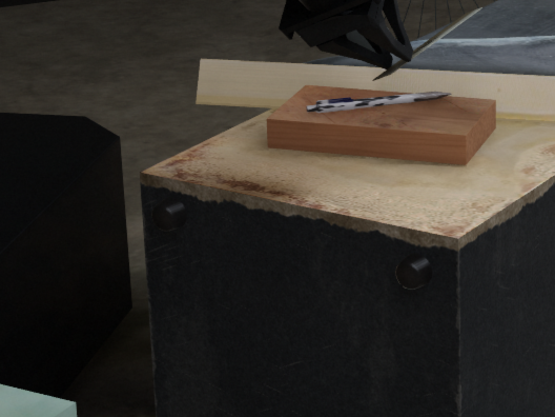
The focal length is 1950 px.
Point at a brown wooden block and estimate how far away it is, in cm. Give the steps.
Position in the image: (445, 117)
Endpoints: (270, 115), (491, 133)
Size in the image = √((491 − 270)² + (133 − 115)²) = 222 px
Actual size ≈ 20.8 cm
Distance = focal length × actual size ÷ size in the image = 1950 × 20.8 ÷ 222 = 182.7 cm
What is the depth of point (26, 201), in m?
1.98
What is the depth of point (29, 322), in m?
1.93
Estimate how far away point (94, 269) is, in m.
2.11
